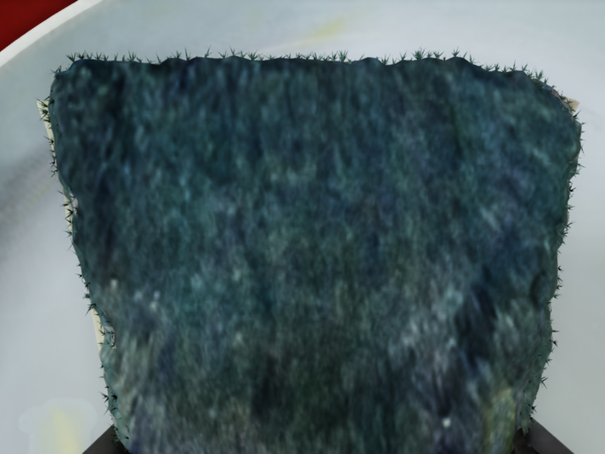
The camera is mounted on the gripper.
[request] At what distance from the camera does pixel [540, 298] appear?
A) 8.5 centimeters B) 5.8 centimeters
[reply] A)
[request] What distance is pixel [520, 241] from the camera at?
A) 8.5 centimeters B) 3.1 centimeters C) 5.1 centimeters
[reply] A)
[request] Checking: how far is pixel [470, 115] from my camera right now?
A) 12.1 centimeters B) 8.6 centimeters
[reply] B)
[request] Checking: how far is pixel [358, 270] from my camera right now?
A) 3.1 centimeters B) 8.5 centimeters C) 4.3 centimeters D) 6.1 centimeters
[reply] B)
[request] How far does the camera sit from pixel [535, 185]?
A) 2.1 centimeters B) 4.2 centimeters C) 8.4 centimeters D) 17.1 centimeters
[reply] C)
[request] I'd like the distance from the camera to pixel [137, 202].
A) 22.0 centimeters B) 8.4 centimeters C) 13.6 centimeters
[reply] B)
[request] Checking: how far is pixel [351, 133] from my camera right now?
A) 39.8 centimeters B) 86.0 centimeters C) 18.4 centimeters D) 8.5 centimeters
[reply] D)
